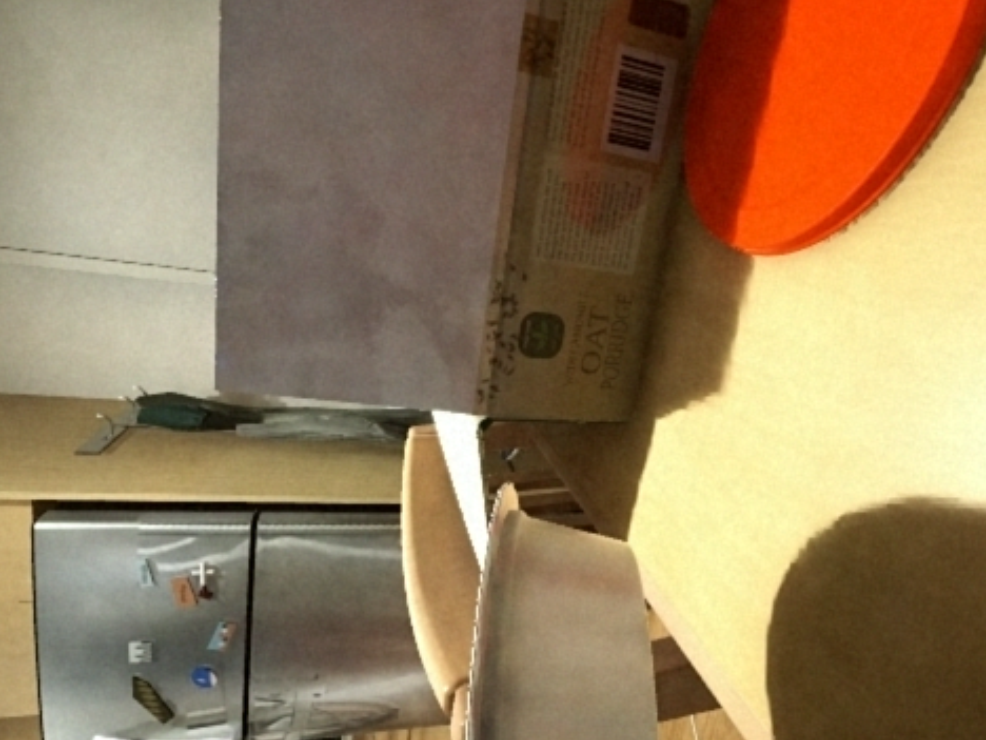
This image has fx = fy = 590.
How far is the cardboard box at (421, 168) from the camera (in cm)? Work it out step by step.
Physical span: about 23.1 cm
Endpoints: (217, 165), (678, 173)
Span in the image = sqrt((678 - 217)^2 + (173 - 165)^2) = 461 px
Depth = focal length * physical span / span in the image = 590 * 23.1 / 461 = 29.6 cm
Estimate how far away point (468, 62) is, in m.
0.282
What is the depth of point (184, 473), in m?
1.692
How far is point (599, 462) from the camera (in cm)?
40.5
